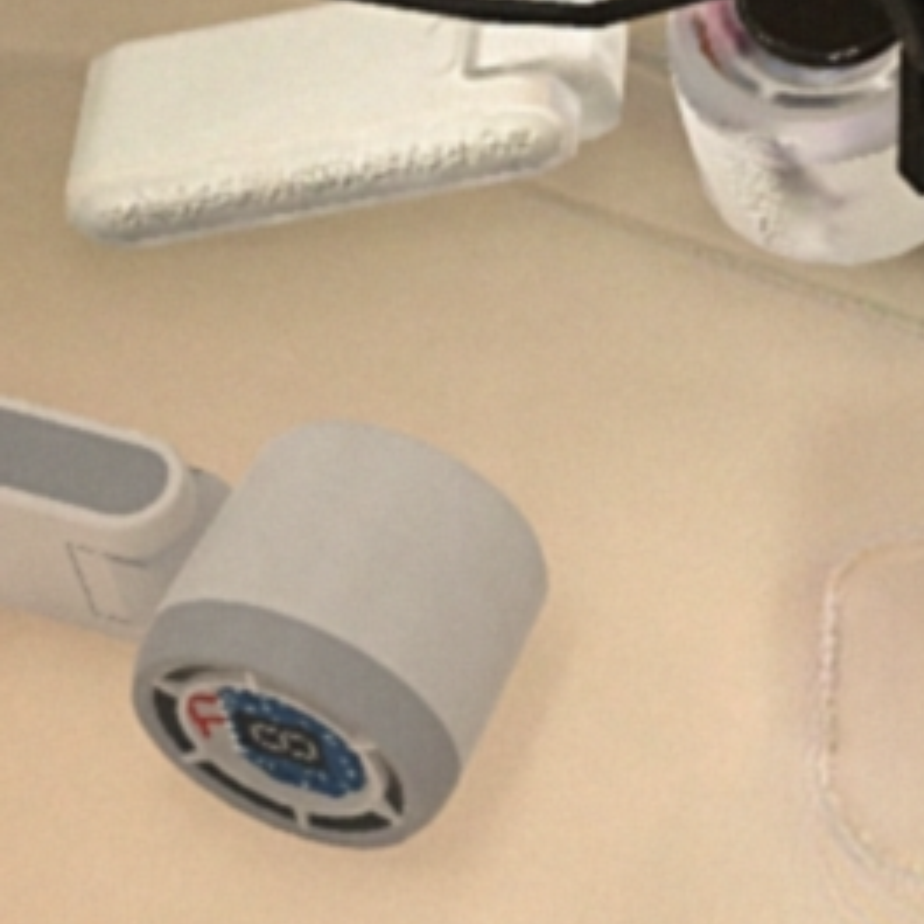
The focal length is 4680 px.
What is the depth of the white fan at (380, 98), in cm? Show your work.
True size: about 10.7 cm
Edges: (73, 155), (626, 53)
Size in the image = sqrt((626 - 73)^2 + (155 - 53)^2) = 562 px
Distance from the camera = focal length * true size / size in the image = 4680 * 10.7 / 562 = 89.1 cm
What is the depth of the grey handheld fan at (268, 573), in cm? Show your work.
True size: about 6.7 cm
Edges: (252, 818), (278, 434)
Size in the image = sqrt((278 - 252)^2 + (818 - 434)^2) = 385 px
Distance from the camera = focal length * true size / size in the image = 4680 * 6.7 / 385 = 81.4 cm
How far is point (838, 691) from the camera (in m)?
0.83
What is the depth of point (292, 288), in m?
0.89
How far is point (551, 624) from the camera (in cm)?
84.3
